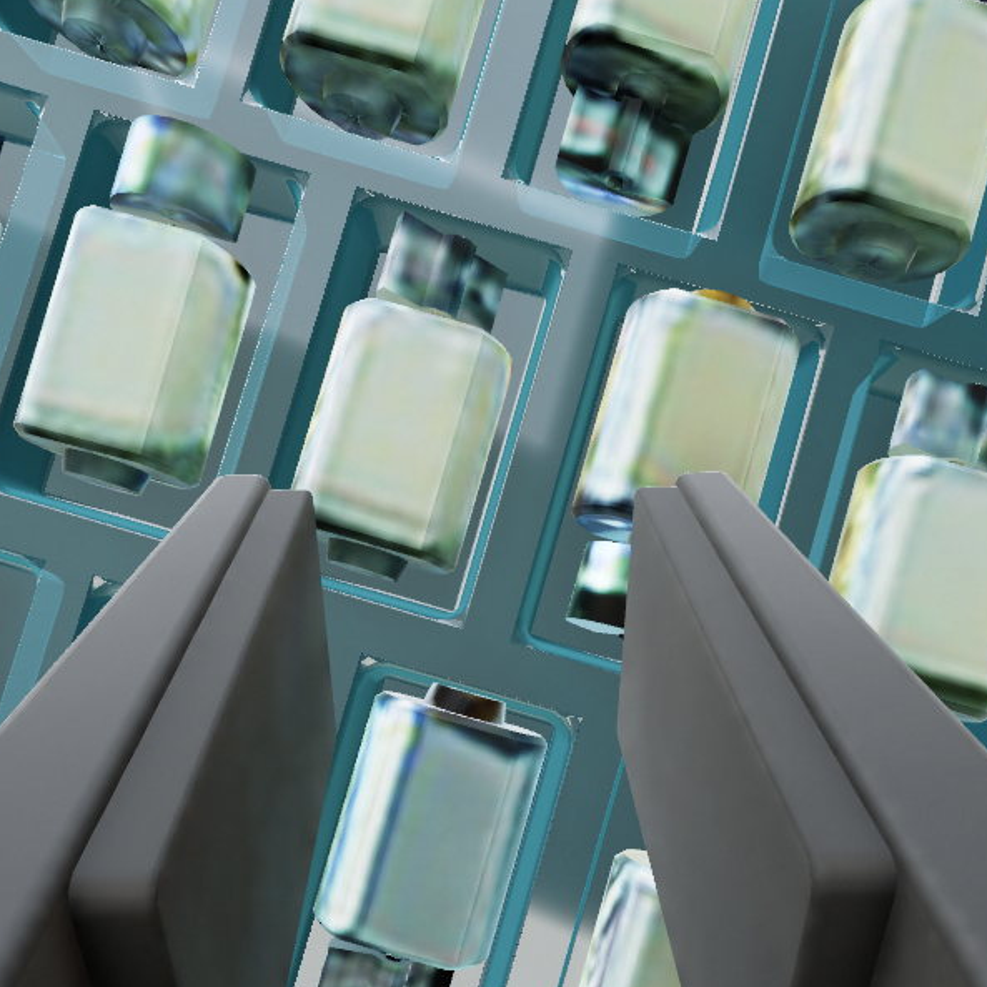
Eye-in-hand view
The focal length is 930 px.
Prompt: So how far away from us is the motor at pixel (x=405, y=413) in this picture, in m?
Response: 0.098 m

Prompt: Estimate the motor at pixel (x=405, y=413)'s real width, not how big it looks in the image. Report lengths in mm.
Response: 19 mm

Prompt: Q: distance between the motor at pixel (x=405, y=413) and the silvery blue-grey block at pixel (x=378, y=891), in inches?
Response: 2.0 in

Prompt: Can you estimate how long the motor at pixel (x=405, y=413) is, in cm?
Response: 4.0 cm

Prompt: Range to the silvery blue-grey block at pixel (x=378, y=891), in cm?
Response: 9.6 cm

